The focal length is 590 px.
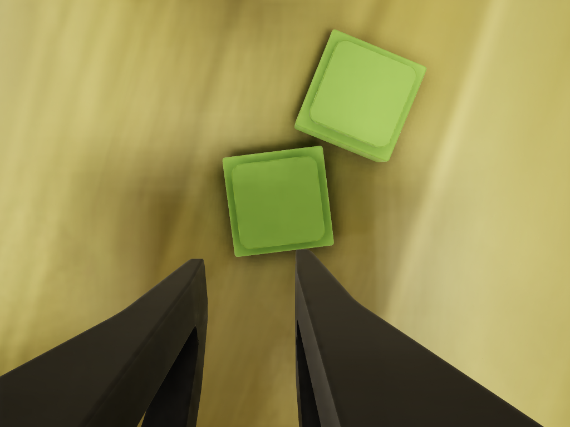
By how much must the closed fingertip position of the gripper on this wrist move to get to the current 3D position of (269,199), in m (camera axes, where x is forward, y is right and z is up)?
(0.059, 0.002, 0.018)

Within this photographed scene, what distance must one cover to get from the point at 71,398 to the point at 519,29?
192mm

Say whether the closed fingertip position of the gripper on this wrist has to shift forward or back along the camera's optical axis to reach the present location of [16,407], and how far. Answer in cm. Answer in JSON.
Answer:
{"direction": "back", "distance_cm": 6.4}

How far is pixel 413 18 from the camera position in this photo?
202mm

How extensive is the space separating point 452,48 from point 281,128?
0.210 feet

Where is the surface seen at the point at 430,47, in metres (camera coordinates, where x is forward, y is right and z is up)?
(0.202, 0.049, 0.057)

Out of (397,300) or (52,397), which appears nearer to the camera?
(52,397)

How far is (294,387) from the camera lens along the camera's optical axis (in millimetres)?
211

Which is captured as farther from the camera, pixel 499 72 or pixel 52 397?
pixel 499 72

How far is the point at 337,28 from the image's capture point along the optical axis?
20.2cm

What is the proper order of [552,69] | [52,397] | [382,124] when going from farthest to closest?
1. [552,69]
2. [382,124]
3. [52,397]

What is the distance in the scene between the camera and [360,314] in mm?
80

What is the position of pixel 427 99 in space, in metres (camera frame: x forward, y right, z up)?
(0.204, 0.049, 0.039)

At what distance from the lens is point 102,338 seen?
0.255ft

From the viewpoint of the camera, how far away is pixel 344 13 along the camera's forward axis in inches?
7.93

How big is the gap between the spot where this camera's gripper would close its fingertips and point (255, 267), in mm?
85

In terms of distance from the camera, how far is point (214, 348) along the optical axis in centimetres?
21.0

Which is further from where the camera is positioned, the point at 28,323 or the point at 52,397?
the point at 28,323

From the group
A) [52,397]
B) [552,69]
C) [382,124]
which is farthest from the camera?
[552,69]

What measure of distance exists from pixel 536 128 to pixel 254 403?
5.44 inches

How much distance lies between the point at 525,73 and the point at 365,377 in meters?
0.17

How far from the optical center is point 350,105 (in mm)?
180

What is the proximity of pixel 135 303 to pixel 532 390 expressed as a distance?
17.1 cm

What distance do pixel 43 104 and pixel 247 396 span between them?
0.407 feet

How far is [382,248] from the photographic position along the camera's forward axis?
8.17 inches

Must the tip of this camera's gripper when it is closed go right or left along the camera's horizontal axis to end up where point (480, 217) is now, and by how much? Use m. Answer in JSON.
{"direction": "right", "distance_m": 0.075}

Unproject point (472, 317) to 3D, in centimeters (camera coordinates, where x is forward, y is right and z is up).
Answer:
(21.0, 6.6, -3.7)
